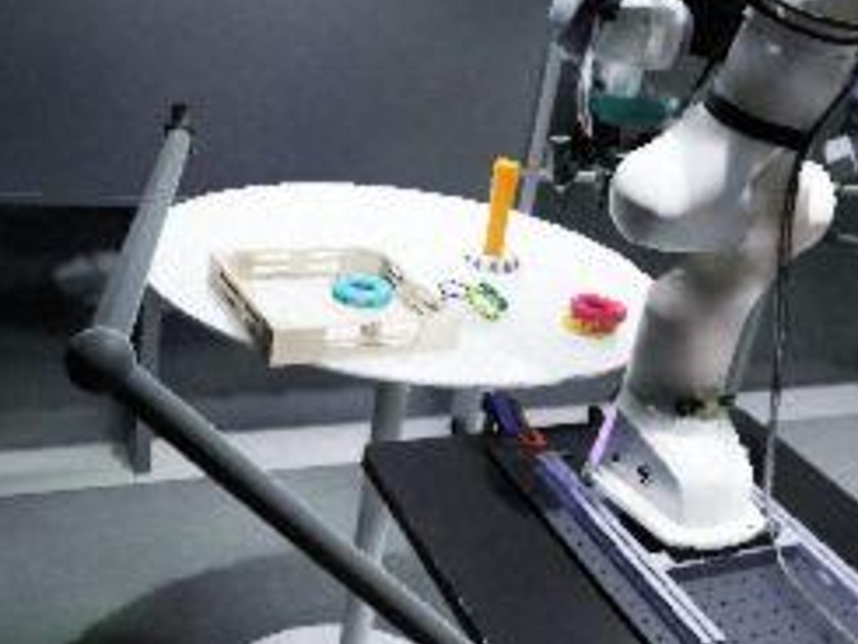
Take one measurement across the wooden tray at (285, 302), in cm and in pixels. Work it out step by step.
Real span ≈ 31.0 cm
Edge pixels: (227, 308), (441, 300)
Apparent span = √((441 - 227)² + (308 - 300)²) = 214 px
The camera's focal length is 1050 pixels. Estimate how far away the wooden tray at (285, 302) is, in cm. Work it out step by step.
Distance from the camera = focal length · real span / apparent span = 1050 · 31.0 / 214 = 152.1 cm
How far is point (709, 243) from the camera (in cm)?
106.2
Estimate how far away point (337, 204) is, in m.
2.082
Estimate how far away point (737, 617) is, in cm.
107.5
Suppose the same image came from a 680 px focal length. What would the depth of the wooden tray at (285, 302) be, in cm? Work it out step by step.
Distance from the camera = focal length · real span / apparent span = 680 · 31.0 / 214 = 98.5 cm
